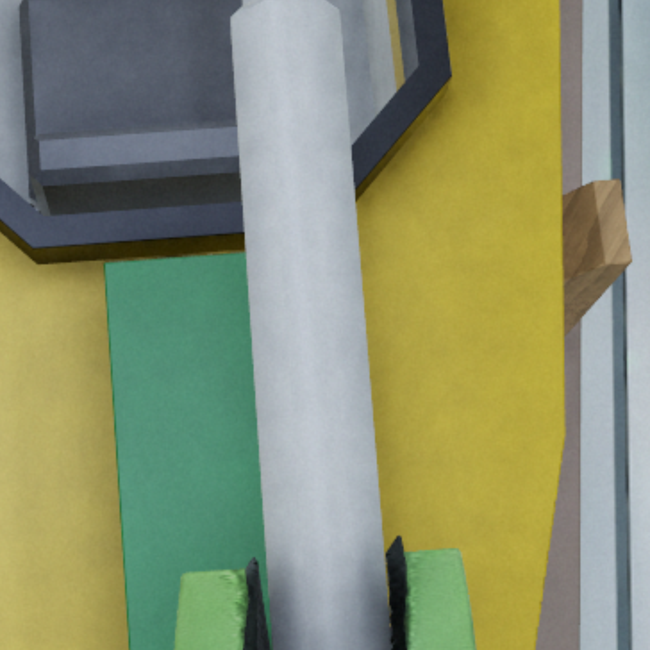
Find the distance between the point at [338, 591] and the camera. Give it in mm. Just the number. 156
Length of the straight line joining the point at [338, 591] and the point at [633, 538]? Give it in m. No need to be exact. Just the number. 0.38
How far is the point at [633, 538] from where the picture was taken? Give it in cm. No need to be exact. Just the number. 52
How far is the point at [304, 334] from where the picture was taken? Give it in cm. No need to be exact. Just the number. 16
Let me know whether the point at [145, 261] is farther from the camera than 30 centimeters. No.
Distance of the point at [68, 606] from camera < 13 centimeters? No.
